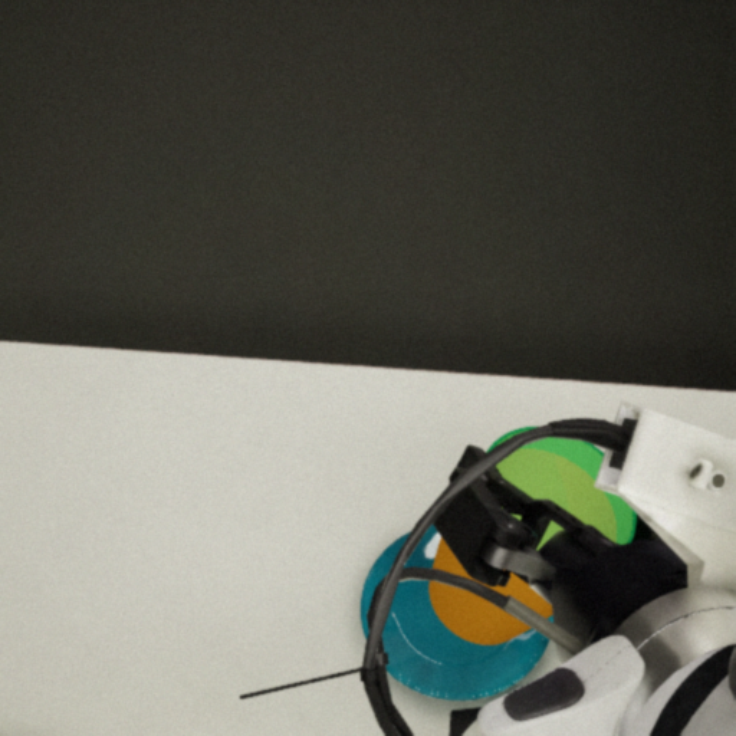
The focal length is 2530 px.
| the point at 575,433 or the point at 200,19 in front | The point at 575,433. |
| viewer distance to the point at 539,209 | 7.6 ft. |
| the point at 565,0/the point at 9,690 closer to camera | The point at 9,690. |
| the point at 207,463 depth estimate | 4.4 ft. |
